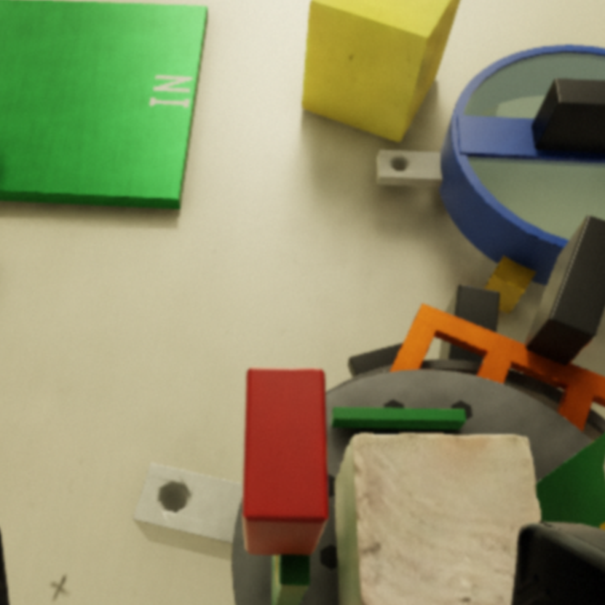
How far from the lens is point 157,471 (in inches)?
7.04

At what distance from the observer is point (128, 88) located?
0.368m

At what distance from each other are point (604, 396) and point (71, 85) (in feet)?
1.038

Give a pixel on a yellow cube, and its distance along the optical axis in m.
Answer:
[412,10], 0.328 m

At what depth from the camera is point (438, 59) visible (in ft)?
1.232

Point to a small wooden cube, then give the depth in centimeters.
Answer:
(450,490), 13.4 centimeters

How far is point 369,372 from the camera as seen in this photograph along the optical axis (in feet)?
0.662

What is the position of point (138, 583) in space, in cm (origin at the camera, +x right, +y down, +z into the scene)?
(-6.5, 11.1, 22.8)

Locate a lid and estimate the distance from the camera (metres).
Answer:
(588, 125), 0.301 metres

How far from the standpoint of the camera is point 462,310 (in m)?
0.244

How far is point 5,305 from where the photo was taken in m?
0.295

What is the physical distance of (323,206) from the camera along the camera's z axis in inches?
13.39

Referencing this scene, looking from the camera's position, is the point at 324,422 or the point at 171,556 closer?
the point at 324,422

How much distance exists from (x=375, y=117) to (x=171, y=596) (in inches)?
10.41

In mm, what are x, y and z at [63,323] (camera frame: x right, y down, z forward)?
(-114, 11, 292)

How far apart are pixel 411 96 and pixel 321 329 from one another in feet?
0.427

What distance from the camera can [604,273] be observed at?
0.659ft

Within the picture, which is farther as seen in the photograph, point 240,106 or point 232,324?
point 240,106

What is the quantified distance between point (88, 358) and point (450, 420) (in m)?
0.175

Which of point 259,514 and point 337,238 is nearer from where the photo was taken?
point 259,514
